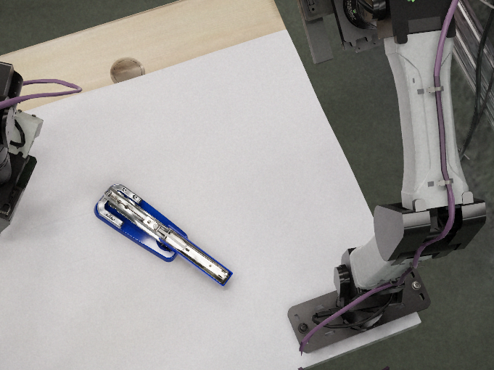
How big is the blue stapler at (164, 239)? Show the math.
Physical size ≈ 21.2 cm
Edge pixels: (102, 195), (225, 283)
Size in pixels = √((225 − 102)² + (283 − 195)²) = 151 px
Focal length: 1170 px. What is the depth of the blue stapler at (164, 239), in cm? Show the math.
Distance from the camera = focal length × physical size ÷ size in pixels = 1170 × 21.2 ÷ 151 = 164.3 cm
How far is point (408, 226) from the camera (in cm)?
120.7
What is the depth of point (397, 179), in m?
2.44
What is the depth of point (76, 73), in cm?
173.9
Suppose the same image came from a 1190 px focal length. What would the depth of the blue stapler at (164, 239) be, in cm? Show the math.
Distance from the camera = focal length × physical size ÷ size in pixels = 1190 × 21.2 ÷ 151 = 167.1 cm
